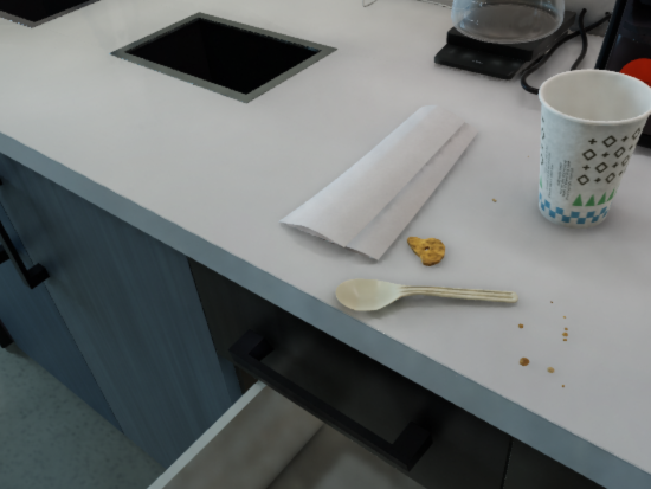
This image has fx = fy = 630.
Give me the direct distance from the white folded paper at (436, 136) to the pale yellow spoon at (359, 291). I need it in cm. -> Roughly 22.3 centimetres.
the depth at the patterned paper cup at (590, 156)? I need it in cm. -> The patterned paper cup at (590, 156) sits about 49.9 centimetres away.
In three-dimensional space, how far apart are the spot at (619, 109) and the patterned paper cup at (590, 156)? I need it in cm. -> My estimate is 7.2 centimetres.
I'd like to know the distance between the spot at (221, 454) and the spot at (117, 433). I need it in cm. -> Just about 80.7 centimetres.
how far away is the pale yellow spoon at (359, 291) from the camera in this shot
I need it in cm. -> Somewhere near 51.7 centimetres.
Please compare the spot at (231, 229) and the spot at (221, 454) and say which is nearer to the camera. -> Going with the spot at (231, 229).
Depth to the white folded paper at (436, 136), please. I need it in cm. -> Somewhere near 65.6 centimetres.
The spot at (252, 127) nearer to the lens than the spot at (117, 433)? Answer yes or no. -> yes
